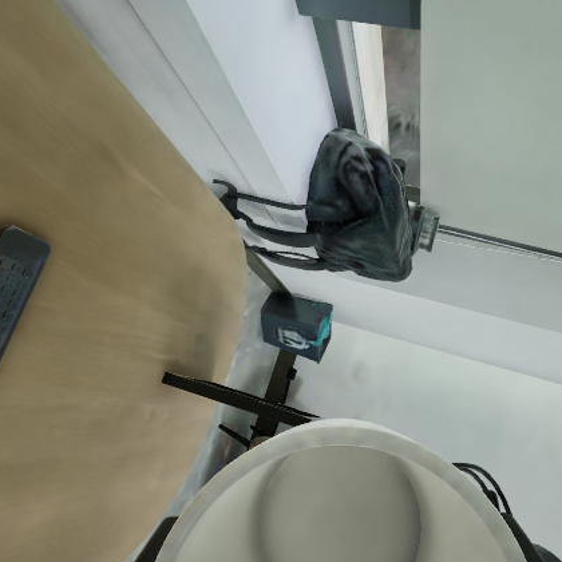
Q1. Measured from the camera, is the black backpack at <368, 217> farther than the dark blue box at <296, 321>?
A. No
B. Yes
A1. A.

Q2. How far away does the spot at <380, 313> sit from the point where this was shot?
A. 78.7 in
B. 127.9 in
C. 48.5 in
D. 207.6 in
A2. A.

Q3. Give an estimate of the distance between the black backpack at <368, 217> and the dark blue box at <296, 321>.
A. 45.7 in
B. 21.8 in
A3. A.

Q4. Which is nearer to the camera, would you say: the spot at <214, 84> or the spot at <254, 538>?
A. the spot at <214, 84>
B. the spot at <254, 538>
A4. B.

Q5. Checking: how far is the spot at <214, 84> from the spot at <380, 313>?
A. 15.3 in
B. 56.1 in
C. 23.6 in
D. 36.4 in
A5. B.

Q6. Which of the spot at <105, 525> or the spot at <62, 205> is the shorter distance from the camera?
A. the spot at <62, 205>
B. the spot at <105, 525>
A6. A.

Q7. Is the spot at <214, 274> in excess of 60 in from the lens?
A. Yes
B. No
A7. B.

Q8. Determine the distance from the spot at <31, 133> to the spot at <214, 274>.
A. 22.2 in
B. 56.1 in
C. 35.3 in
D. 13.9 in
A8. D.

